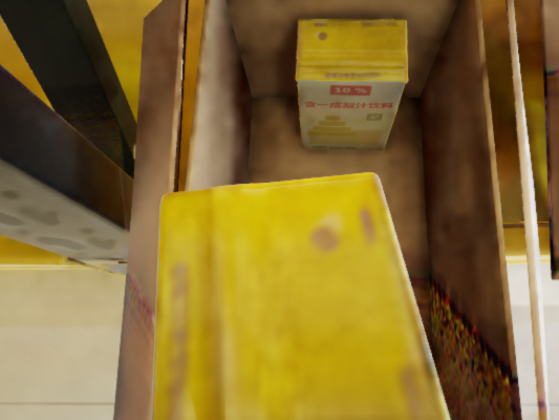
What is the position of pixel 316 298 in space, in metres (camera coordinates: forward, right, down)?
(0.077, 0.006, 0.014)

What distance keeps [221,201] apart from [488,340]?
0.19 m

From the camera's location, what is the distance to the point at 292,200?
0.09 m

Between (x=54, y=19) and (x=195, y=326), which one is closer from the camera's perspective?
(x=195, y=326)

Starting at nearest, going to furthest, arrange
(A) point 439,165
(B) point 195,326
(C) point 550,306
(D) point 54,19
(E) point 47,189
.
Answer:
(B) point 195,326
(E) point 47,189
(D) point 54,19
(A) point 439,165
(C) point 550,306

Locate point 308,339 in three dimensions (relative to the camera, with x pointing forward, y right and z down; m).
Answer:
(0.073, 0.004, 0.019)

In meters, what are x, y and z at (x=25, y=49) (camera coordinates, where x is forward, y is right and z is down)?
(0.297, -0.151, -0.095)

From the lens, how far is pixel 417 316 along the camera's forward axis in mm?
75

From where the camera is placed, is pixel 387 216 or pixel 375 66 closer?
pixel 387 216

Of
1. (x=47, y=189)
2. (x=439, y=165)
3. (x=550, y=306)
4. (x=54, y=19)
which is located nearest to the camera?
(x=47, y=189)

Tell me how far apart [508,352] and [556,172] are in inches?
3.49

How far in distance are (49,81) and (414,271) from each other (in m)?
0.28

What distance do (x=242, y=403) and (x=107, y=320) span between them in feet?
2.43

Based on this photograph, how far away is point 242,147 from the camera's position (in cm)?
35.1

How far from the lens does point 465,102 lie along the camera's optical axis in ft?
0.85

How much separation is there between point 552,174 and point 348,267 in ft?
0.63

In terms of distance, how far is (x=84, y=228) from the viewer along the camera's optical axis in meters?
0.28

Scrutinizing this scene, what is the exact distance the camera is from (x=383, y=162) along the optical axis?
37.1 centimetres

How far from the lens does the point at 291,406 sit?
0.221ft

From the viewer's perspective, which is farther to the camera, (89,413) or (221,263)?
(89,413)

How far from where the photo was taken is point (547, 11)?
0.25 meters

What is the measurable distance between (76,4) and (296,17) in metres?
0.12

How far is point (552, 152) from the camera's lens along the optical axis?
23.0 cm
